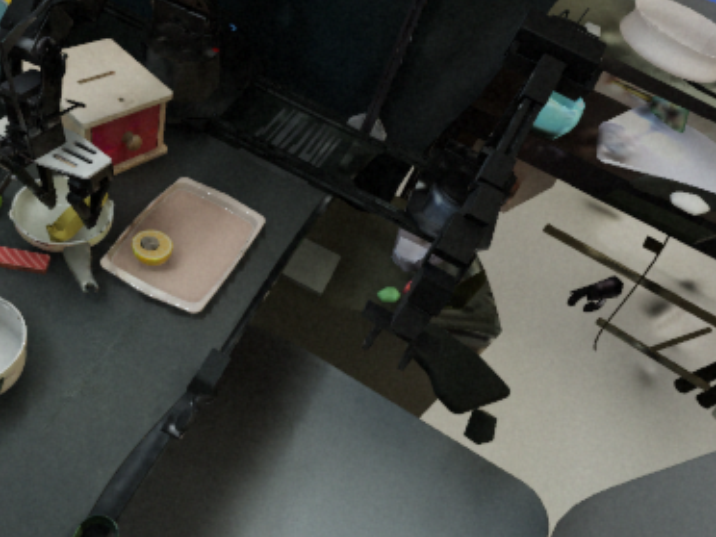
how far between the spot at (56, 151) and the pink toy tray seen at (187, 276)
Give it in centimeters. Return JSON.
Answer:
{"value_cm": 22.0}
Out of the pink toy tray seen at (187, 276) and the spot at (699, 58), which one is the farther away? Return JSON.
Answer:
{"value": "spot at (699, 58)"}
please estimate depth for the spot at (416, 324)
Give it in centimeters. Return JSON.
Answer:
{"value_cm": 64.0}
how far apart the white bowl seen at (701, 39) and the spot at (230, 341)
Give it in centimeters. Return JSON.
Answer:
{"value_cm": 115.1}
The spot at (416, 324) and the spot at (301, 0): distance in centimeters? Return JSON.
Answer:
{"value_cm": 65.9}
